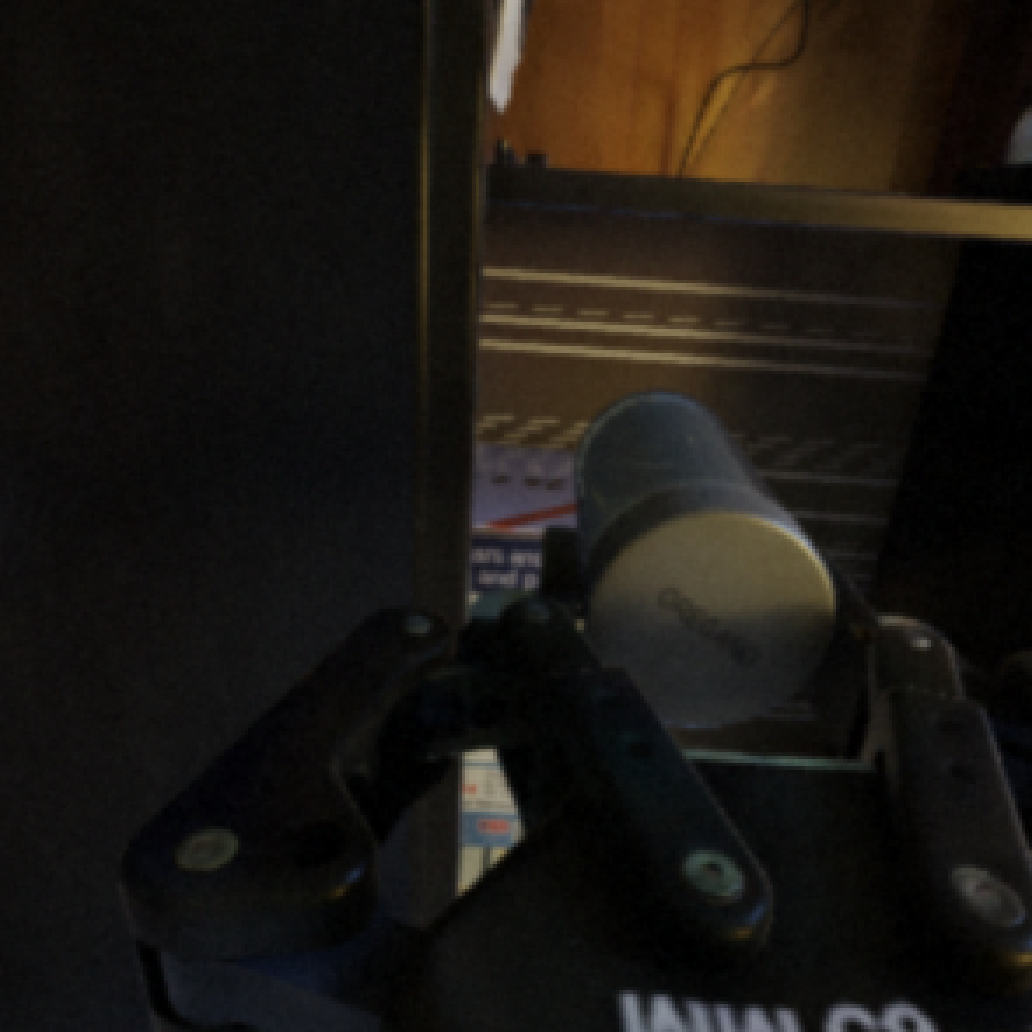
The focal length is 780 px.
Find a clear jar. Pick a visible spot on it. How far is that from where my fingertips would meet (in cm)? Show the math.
Where the fingertips would meet: at (682, 568), depth ~ 17.2 cm
Clear jar: at (662, 446), depth ~ 16.4 cm
Ahead = object depth - fingertip depth = 16.4 - 17.2 = -0.8 cm
Right of the fingertips ~ -0.4 cm
Down from the fingertips ~ -2.6 cm
Straight-line distance = sqrt(ahead**2 + right**2 + down**2) = sqrt((-0.8)**2 + (-0.4)**2 + (-2.6)**2) = 2.7 cm
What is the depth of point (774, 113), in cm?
126.0
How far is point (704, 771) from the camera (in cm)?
9.6
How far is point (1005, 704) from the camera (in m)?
0.12
